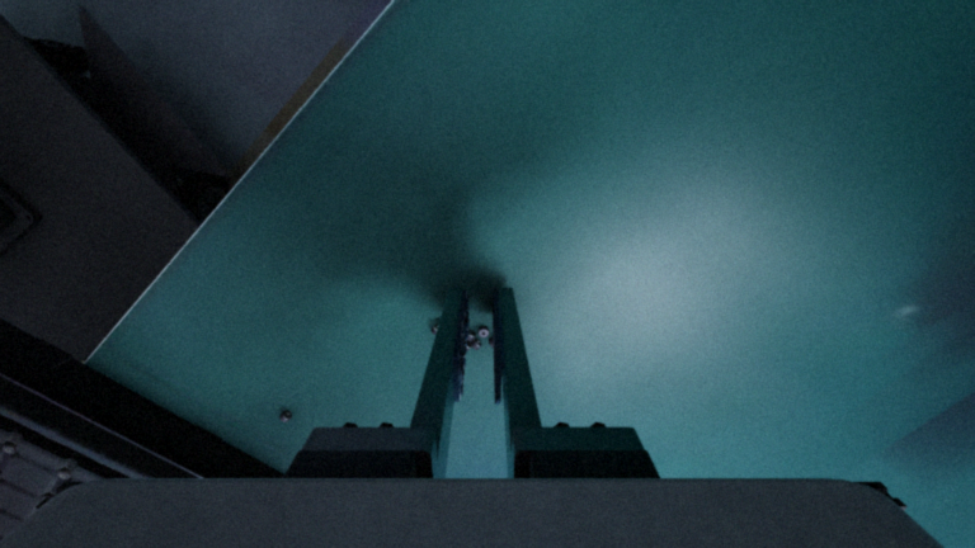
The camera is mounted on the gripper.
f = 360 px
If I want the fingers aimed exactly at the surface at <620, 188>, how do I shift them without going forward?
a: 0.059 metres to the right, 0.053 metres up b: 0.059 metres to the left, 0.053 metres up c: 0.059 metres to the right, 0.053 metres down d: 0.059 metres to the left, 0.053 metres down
a
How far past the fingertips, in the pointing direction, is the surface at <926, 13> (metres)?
0.006 metres
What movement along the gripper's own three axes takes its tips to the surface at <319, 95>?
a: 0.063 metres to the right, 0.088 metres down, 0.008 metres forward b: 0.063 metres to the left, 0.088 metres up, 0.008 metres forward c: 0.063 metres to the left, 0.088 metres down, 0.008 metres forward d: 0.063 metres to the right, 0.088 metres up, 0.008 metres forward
b
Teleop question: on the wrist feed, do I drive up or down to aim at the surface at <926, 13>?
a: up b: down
a
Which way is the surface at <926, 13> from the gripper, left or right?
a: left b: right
b
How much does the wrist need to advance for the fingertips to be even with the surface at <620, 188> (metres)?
0.006 metres
